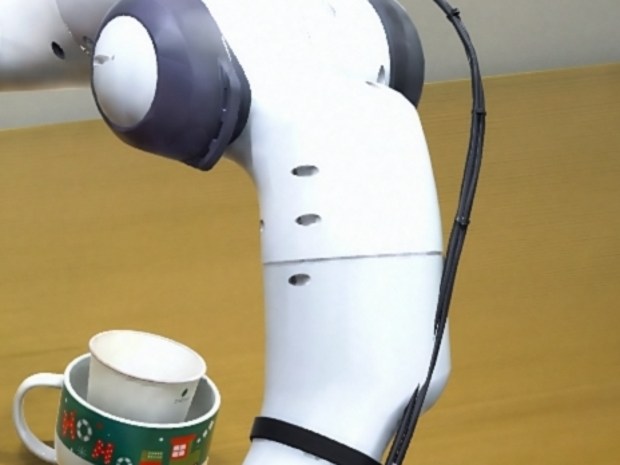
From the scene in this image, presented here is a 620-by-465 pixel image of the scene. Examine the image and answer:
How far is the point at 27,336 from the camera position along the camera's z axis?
4.293m

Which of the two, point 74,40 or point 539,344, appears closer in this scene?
point 74,40

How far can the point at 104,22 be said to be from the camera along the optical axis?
3.270 metres

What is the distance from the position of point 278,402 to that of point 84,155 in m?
1.412

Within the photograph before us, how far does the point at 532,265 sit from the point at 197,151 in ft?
4.427

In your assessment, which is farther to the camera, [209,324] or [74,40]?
[209,324]

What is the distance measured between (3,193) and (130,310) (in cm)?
20.9

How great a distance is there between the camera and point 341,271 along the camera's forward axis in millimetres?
3193

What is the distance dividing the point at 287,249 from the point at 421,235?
8.0 centimetres

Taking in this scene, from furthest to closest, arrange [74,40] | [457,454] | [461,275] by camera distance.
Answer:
[461,275] → [457,454] → [74,40]

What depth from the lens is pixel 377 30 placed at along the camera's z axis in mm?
3314

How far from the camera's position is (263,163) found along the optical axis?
127.33 inches

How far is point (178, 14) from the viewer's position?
323.6 centimetres

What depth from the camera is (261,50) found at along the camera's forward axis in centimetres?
324.8

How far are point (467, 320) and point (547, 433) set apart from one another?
0.186m

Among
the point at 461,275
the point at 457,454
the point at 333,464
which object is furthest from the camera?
the point at 461,275

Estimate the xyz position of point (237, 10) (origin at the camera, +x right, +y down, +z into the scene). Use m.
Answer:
(-0.044, -0.135, 3.258)

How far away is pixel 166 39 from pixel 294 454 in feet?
0.860

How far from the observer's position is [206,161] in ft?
10.640

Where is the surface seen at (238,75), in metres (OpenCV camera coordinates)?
(-0.043, -0.094, 3.231)

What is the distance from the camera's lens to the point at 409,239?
3205 mm

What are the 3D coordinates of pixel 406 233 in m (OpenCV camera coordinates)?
(0.058, 0.000, 3.205)
